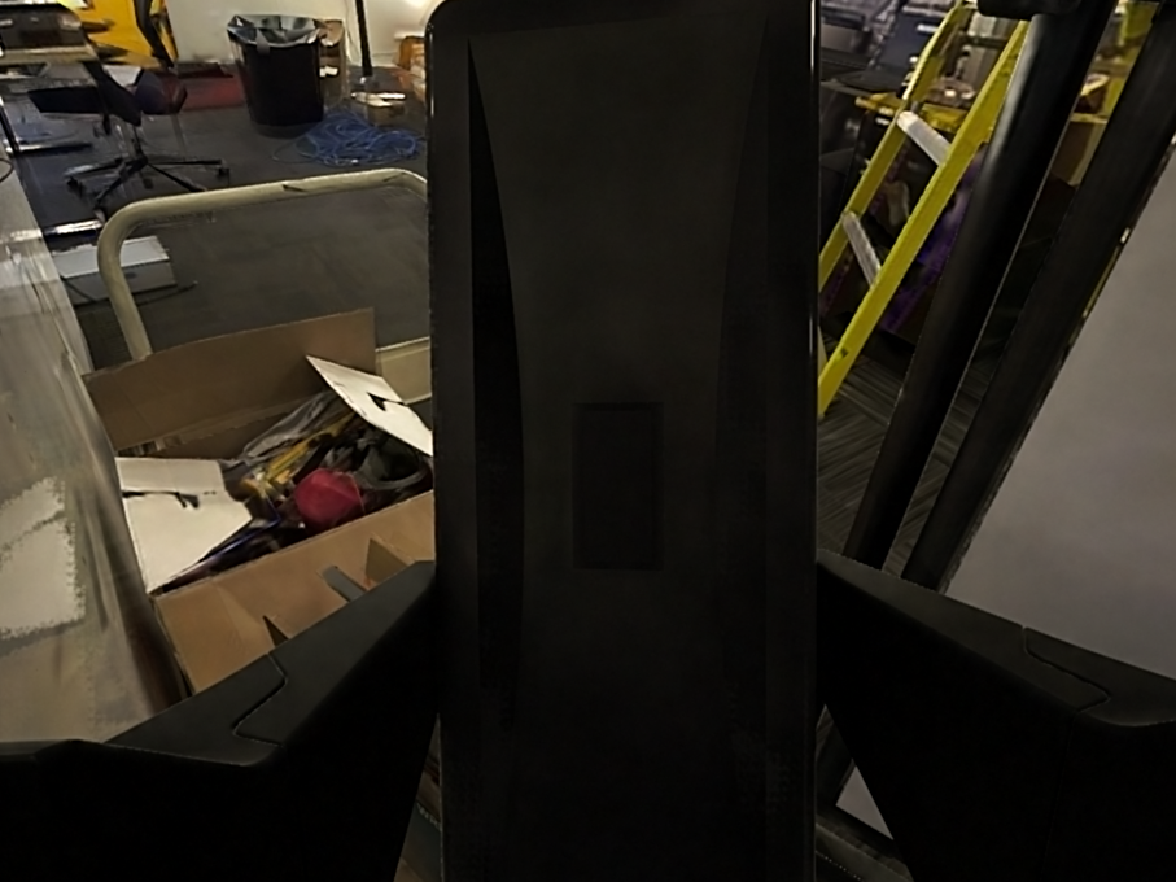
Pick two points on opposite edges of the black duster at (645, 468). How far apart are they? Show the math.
Actual span ≈ 4.7 cm
Edges: (433, 468), (817, 468)
Apparent span = 817 - 433 = 384 px
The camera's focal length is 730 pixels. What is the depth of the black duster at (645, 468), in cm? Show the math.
Depth = focal length * actual span / apparent span = 730 * 4.7 / 384 = 8.9 cm
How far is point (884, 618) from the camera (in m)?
0.08
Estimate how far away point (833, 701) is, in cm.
9.5
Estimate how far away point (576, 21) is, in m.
0.09
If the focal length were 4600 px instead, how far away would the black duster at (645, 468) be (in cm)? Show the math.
Depth = focal length * actual span / apparent span = 4600 * 4.7 / 384 = 56.3 cm
